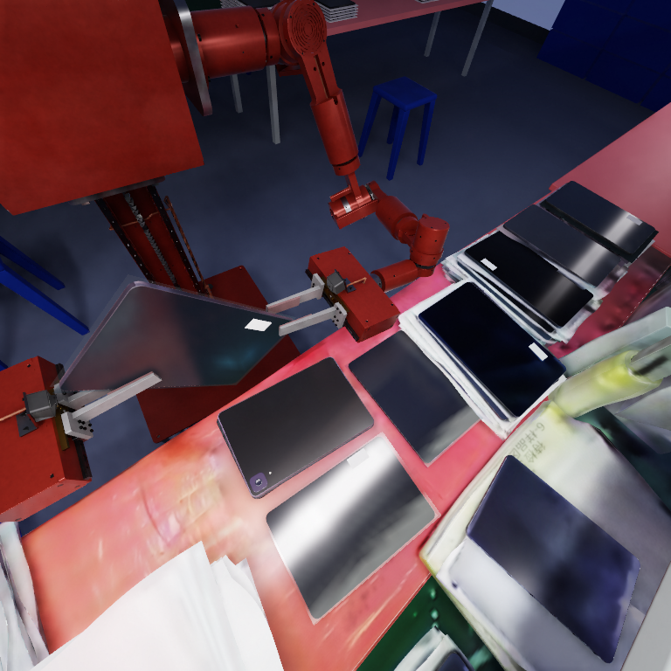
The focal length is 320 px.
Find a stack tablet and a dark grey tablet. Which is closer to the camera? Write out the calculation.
Stack tablet: at (549, 284), depth: about 75.4 cm
Dark grey tablet: at (176, 354), depth: about 39.2 cm
Comparison: 39.2 < 75.4
Closer to the camera: dark grey tablet
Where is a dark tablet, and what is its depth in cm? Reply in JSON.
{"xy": [580, 577], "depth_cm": 49.3}
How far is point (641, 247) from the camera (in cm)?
88.4
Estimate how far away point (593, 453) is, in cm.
60.9
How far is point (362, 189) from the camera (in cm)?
73.4
